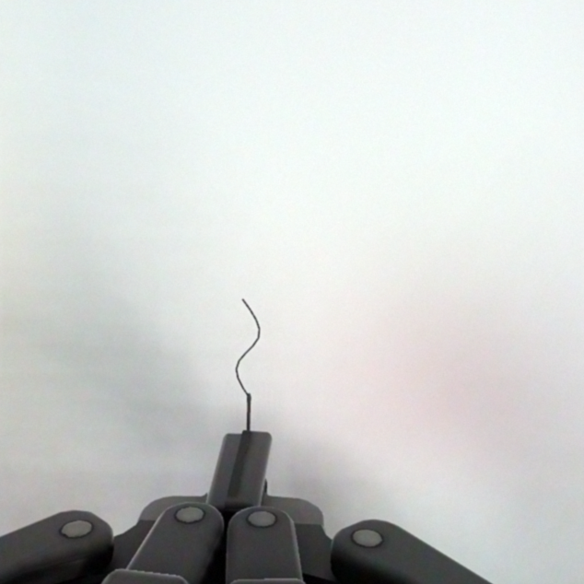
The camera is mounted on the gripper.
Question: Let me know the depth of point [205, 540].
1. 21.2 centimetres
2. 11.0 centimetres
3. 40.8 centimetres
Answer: 2. 11.0 centimetres

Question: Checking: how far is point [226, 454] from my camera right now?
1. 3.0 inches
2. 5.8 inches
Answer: 2. 5.8 inches

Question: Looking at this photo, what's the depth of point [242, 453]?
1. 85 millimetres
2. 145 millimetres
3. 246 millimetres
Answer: 2. 145 millimetres

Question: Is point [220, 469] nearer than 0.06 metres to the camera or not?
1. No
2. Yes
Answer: 1. No

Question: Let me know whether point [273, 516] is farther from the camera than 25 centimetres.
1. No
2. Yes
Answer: 1. No

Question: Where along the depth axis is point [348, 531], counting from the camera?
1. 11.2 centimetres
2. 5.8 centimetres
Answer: 1. 11.2 centimetres

